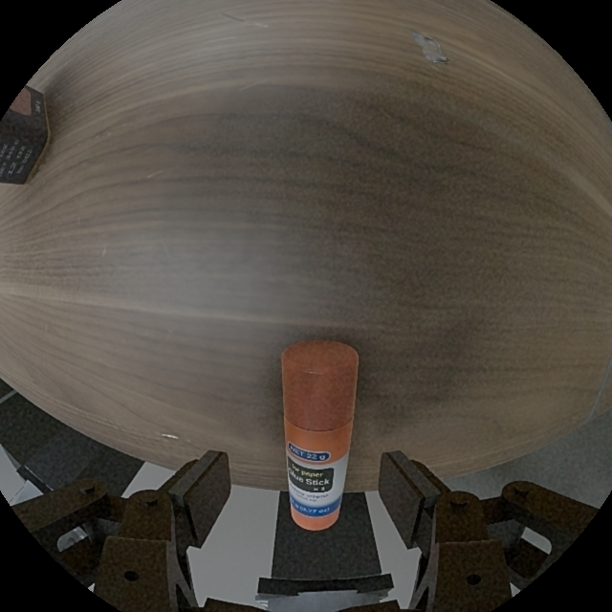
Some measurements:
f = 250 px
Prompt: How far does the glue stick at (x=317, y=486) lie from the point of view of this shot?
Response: 3.3 inches.

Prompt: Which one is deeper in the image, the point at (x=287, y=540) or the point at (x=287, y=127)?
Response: The point at (x=287, y=540).

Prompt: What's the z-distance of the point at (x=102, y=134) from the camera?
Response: 3.1 inches.

